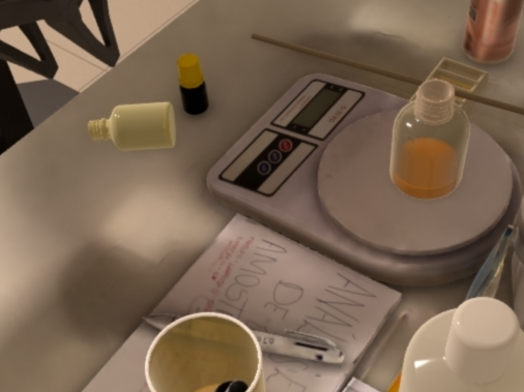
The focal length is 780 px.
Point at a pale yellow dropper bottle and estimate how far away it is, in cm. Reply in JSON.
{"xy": [152, 118], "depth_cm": 67.5}
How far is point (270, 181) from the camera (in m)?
0.64
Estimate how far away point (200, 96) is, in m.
0.71
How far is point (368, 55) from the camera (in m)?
0.76
